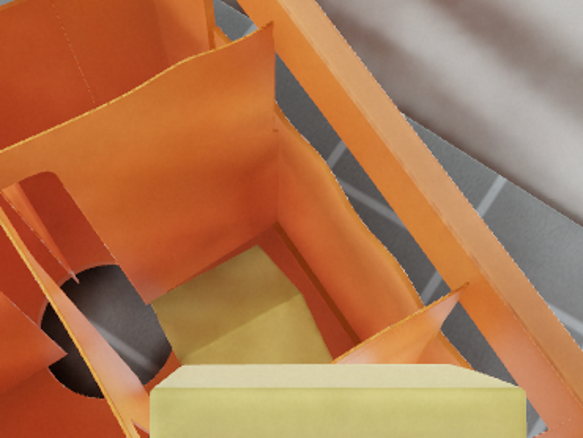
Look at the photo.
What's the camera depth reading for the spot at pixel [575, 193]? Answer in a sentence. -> The picture puts the spot at pixel [575, 193] at a depth of 11.5 in.
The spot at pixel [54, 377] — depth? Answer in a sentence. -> As far as I can tell, the spot at pixel [54, 377] is 10.9 in from the camera.
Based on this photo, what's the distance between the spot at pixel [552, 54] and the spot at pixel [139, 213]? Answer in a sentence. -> Taking depth into account, the spot at pixel [552, 54] and the spot at pixel [139, 213] are 4.3 in apart.
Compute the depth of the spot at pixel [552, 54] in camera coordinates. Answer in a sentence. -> The picture puts the spot at pixel [552, 54] at a depth of 9.5 in.
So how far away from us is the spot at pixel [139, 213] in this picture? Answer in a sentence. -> The scene depth at the spot at pixel [139, 213] is 8.8 in.
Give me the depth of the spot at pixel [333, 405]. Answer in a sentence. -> Along the camera's viewing axis, the spot at pixel [333, 405] is 3.4 in out.
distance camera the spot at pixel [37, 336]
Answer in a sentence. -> From where the picture was taken, the spot at pixel [37, 336] is about 9.9 in away.
